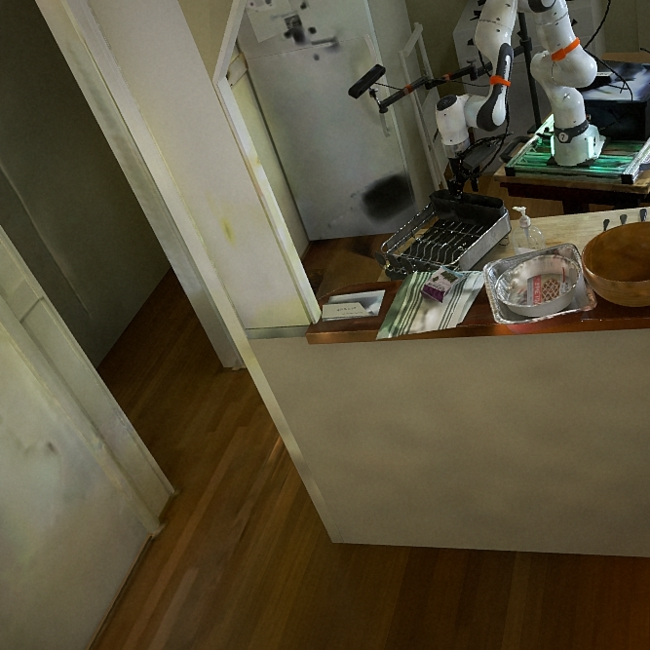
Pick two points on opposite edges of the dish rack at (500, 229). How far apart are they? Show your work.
Real span ≈ 40.6 cm
Edges: (387, 240), (507, 233)
Span in the image = sqrt((507 - 387)^2 + (240 - 233)^2) = 120 px
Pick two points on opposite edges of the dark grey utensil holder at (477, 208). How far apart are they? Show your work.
Real span ≈ 10.5 cm
Edges: (463, 223), (468, 193)
Span in the image = sqrt((468 - 463)^2 + (223 - 193)^2) = 30 px
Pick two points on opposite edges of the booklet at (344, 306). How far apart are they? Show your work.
Real span ≈ 18.5 cm
Edges: (322, 309), (381, 302)
Span in the image = sqrt((381 - 322)^2 + (309 - 302)^2) = 59 px
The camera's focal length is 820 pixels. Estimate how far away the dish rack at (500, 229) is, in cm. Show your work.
Depth = focal length * real span / span in the image = 820 * 40.6 / 120 = 277.4 cm
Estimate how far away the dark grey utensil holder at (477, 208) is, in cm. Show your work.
Depth = focal length * real span / span in the image = 820 * 10.5 / 30 = 287.0 cm
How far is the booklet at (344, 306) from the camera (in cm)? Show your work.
Depth = focal length * real span / span in the image = 820 * 18.5 / 59 = 257.1 cm
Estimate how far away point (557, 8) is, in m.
2.613
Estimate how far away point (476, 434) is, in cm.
257.3
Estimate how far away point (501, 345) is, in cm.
230.0
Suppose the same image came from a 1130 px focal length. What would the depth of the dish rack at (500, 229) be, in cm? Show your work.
Depth = focal length * real span / span in the image = 1130 * 40.6 / 120 = 382.3 cm
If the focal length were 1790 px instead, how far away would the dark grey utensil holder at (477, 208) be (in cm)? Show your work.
Depth = focal length * real span / span in the image = 1790 * 10.5 / 30 = 626.5 cm
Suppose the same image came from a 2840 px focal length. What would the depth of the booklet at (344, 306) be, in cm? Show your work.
Depth = focal length * real span / span in the image = 2840 * 18.5 / 59 = 890.5 cm
